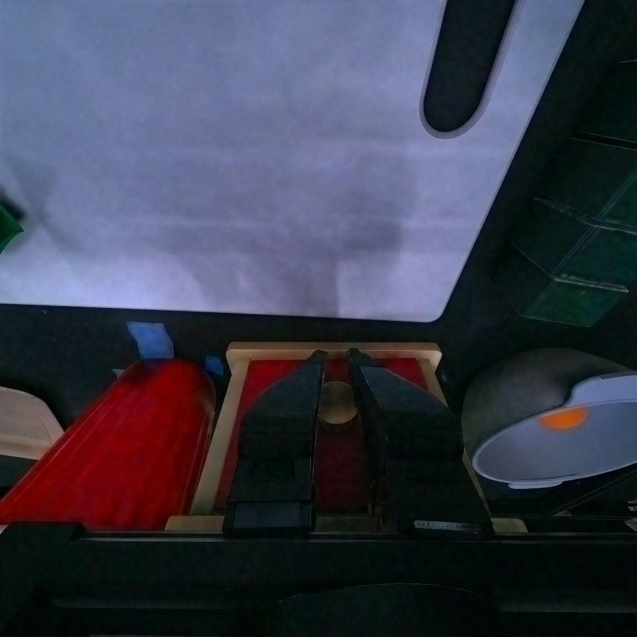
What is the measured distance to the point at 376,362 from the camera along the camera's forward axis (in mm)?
123

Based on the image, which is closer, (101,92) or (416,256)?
(101,92)

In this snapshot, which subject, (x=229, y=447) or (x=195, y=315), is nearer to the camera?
(x=229, y=447)

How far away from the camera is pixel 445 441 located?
0.070 m

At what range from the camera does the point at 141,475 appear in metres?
0.133

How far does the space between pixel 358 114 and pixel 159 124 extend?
0.254ft

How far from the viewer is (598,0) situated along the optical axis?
0.087 meters

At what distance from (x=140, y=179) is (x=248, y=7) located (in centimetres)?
7.5

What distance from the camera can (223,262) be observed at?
144 mm

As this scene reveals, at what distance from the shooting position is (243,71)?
3.74 inches

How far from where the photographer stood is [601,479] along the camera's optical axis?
31.4cm

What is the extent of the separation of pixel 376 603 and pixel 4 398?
13.57 inches

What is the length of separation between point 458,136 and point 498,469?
241 mm

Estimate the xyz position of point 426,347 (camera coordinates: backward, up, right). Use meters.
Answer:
(-0.184, -0.020, 0.074)

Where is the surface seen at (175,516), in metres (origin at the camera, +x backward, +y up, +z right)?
(-0.111, -0.082, -0.059)

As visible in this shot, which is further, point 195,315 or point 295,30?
point 195,315

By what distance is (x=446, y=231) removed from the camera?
0.433ft
